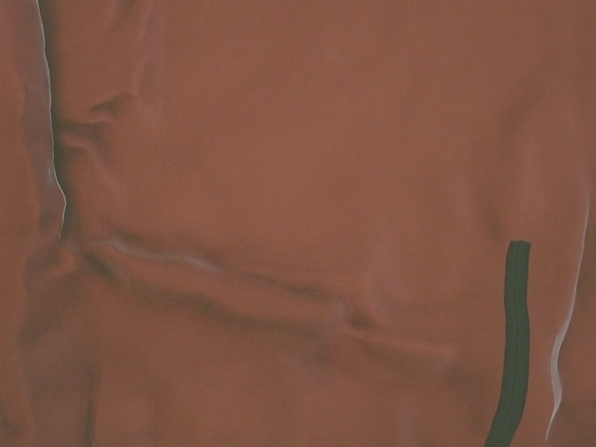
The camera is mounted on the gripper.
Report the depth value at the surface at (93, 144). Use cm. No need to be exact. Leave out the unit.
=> 23
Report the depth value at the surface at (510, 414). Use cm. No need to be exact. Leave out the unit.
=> 22
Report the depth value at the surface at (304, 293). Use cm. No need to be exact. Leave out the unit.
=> 22
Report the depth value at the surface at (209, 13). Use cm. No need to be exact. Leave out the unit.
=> 24
